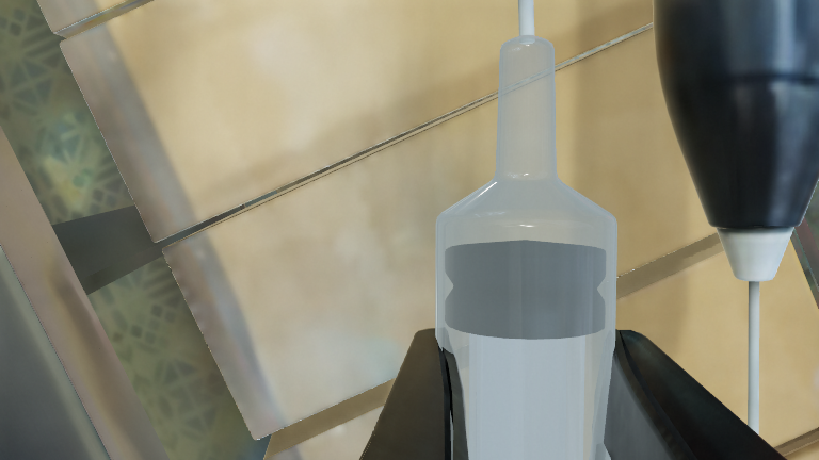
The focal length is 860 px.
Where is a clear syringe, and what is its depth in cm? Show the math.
Pixel: (535, 280)
Opposite edges: (436, 229), (617, 229)
Span in pixels = 617 - 436 = 181 px
Real span ≈ 1.8 cm
Distance = focal length · real span / span in pixels = 860 · 1.8 / 181 = 8.6 cm
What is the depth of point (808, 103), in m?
0.134
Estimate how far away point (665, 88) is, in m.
0.144
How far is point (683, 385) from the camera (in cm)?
8.1
